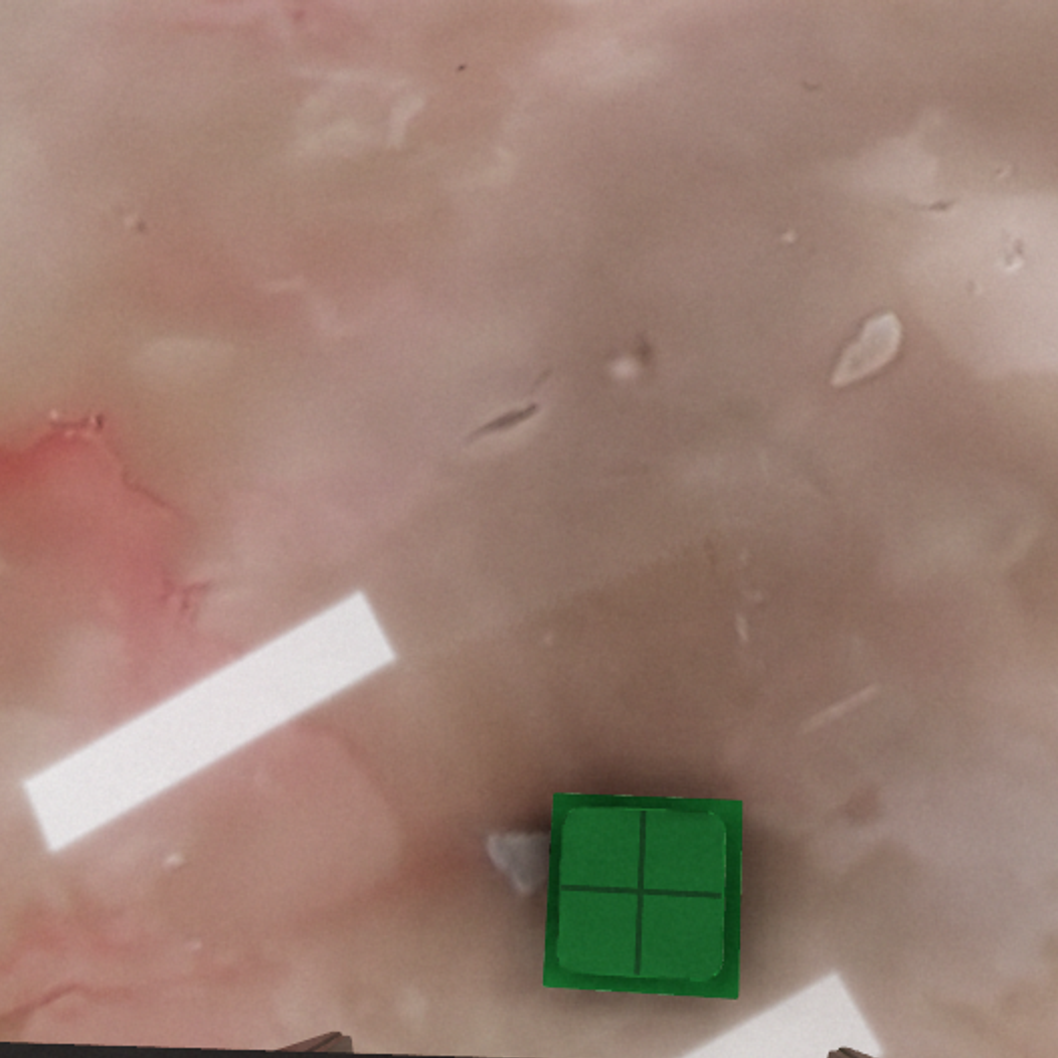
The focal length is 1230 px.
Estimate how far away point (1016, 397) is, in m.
0.23
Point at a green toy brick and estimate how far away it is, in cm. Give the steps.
Position in the image: (654, 922)
Opposite edges: (640, 993), (648, 796)
Size in pixels = √((648 - 640)² + (993 - 796)²) = 197 px
True size ≈ 3.2 cm
Depth = focal length × true size / size in pixels = 1230 × 3.2 / 197 = 20.0 cm
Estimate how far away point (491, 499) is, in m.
0.24
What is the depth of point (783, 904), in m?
0.22
